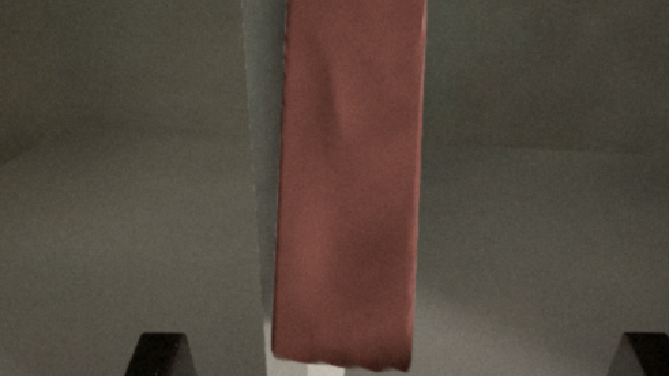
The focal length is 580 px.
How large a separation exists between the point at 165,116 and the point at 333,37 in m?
0.536

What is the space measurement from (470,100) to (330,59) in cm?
48.1

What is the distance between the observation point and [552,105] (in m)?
0.555

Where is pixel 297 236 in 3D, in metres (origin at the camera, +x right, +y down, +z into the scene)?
(-0.007, 0.009, 0.107)

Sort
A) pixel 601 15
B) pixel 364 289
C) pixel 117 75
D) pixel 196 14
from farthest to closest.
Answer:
pixel 117 75 → pixel 196 14 → pixel 601 15 → pixel 364 289

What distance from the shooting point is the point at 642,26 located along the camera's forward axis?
0.515m

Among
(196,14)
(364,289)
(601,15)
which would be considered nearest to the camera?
(364,289)

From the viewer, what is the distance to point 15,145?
0.548m

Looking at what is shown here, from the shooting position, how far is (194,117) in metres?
0.607

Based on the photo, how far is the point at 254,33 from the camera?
127 mm

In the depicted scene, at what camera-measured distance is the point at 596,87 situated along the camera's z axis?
543mm

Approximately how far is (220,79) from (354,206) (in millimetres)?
505

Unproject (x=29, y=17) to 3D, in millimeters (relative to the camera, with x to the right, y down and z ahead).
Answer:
(-283, -159, 557)

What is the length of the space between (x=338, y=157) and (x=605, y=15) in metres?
0.501

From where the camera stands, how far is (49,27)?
1.922 feet

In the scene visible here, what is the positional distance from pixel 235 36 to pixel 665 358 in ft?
1.735

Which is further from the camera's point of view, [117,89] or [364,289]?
[117,89]

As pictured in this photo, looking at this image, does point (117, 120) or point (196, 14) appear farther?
point (117, 120)

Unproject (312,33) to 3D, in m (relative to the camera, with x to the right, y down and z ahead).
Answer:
(-0.004, -0.028, 0.106)

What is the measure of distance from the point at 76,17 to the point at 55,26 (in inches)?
1.01

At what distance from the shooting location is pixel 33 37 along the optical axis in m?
0.564

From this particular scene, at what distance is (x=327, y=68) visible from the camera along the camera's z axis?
0.345ft

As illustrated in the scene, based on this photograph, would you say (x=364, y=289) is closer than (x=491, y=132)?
Yes
